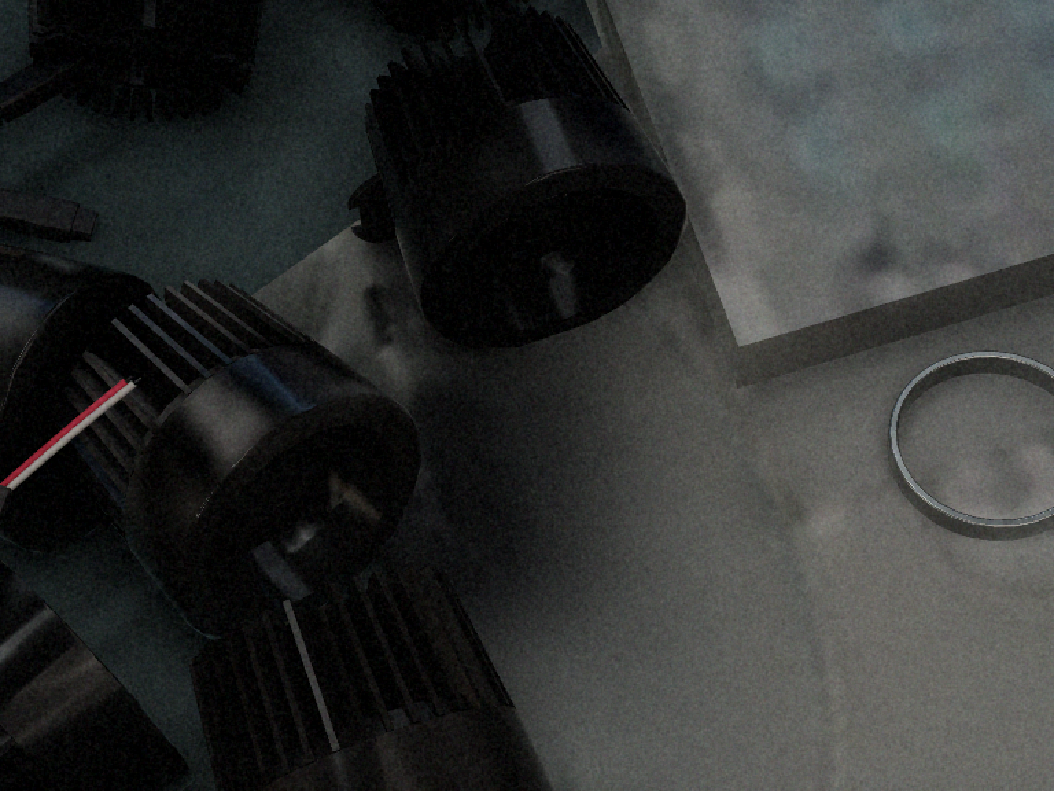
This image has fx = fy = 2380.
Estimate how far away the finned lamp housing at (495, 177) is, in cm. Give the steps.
Physical size ≈ 7.2 cm
Edge pixels: (406, 48), (594, 319)
Size in the image = sqrt((594 - 406)^2 + (319 - 48)^2) = 330 px
Depth = focal length * physical size / size in the image = 2380 * 7.2 / 330 = 51.9 cm
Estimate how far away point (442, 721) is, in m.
0.42
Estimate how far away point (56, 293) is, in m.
0.47
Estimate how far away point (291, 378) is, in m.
0.46
